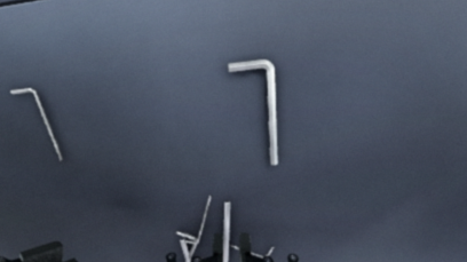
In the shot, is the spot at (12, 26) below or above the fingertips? In the shot, the spot at (12, 26) is above the fingertips.
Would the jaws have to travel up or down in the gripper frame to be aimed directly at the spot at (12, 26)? In the end effector's frame, pointing straight at the spot at (12, 26) requires the gripper to move up.
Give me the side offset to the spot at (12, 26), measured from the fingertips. To be in line with the spot at (12, 26), the fingertips should slide 15.3 cm left.
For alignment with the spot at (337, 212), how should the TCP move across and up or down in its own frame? In the gripper frame, pointing the fingers straight at the spot at (337, 212) calls for a shift of 9.5 cm right and 1.4 cm up.
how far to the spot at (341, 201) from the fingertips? The spot at (341, 201) is located 10.3 cm from the end effector's fingertips.
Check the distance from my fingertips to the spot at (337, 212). The spot at (337, 212) lies roughly 9.9 cm from the fingertips.
